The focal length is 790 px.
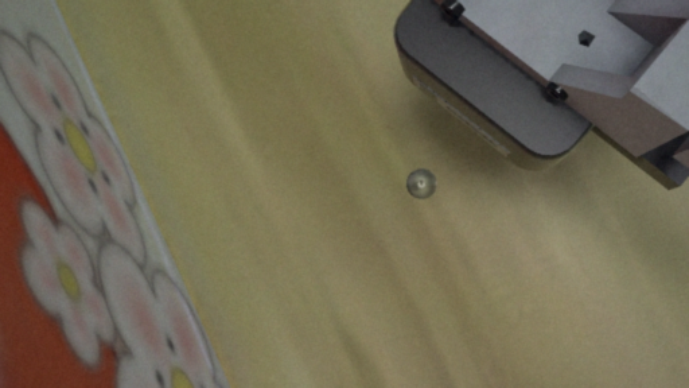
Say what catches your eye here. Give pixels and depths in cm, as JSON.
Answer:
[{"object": "silver thumbtack", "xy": [417, 187], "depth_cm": 26.7}]

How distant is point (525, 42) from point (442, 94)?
2.2 centimetres

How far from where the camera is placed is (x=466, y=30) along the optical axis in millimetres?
149

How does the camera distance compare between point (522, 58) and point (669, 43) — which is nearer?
point (669, 43)

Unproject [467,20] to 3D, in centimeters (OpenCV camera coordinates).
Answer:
(2.2, -3.1, 14.3)

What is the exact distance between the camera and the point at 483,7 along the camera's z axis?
0.465 feet

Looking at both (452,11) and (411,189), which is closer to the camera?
(452,11)

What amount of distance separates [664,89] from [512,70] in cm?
3.8

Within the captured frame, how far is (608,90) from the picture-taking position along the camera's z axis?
0.406 ft

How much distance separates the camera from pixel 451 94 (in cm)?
15.0

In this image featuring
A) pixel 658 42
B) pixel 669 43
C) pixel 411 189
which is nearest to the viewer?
pixel 669 43

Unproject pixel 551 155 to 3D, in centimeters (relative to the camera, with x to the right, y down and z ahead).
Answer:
(3.8, -0.7, 14.5)

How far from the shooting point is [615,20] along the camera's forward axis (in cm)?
13.9

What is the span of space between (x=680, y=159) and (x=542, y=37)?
0.03 meters

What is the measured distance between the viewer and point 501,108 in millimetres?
147

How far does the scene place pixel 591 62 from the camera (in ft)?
0.45

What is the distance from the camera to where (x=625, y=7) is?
135 millimetres

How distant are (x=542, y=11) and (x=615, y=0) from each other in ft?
0.04
